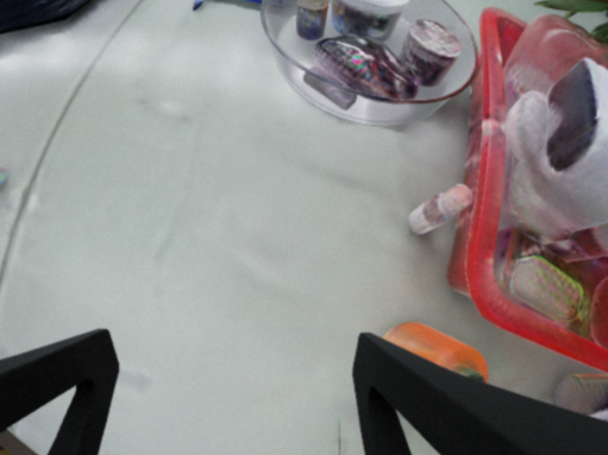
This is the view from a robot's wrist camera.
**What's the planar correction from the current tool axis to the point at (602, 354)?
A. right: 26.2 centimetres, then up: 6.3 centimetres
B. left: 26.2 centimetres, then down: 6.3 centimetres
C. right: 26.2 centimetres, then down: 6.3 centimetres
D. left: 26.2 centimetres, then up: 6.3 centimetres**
C.

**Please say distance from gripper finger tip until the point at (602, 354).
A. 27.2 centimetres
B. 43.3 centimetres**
A.

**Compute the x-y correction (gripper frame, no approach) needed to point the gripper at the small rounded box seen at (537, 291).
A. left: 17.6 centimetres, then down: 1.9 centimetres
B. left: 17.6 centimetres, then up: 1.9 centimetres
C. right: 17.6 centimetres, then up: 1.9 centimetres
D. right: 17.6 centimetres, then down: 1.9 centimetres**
D.

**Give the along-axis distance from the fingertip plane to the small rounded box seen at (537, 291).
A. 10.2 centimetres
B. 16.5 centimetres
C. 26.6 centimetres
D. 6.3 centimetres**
D.

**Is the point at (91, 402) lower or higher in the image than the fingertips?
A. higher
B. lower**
B.

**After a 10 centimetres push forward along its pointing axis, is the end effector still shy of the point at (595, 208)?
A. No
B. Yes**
A.

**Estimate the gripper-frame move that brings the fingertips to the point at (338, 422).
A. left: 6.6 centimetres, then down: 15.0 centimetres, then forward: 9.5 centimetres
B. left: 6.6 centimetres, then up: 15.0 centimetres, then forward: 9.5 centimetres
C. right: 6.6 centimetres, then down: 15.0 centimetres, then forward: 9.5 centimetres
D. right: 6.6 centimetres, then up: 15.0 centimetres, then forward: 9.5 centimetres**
C.

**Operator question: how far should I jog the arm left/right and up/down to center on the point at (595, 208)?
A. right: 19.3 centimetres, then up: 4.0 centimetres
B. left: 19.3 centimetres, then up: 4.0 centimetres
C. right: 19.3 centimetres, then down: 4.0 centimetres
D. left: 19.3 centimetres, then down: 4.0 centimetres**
A.

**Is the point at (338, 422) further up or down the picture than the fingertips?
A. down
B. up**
A.

